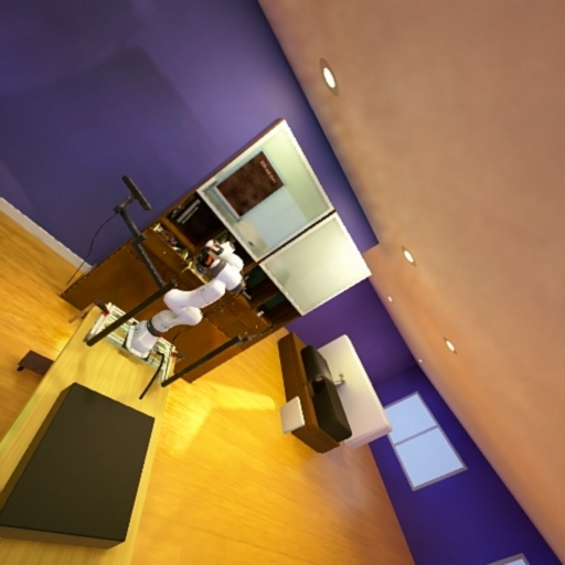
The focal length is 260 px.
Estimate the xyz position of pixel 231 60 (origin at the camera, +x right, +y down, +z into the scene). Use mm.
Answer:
(-351, -1520, 1804)

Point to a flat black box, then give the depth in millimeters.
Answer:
(75,483), 925 millimeters

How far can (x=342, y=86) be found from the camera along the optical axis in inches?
50.25

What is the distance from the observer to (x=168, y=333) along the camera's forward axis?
2435 mm

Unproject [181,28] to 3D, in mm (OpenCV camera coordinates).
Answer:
(-648, -1631, 1692)

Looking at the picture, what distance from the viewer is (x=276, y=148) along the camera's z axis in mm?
1759

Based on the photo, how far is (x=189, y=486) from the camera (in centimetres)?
216.7

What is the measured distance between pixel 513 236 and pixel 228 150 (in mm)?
1932

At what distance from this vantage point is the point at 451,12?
56.0cm

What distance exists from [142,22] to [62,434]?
229.6 centimetres

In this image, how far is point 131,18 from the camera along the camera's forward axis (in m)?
1.641

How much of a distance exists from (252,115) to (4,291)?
6.998 ft

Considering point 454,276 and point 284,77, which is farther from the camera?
point 284,77

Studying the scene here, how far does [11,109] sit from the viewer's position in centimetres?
179.2

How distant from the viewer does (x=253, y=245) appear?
209.5 cm

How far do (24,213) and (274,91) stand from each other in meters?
2.197

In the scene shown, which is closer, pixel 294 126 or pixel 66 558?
pixel 66 558

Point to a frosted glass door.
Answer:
(278,179)

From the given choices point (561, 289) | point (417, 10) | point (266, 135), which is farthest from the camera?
point (266, 135)
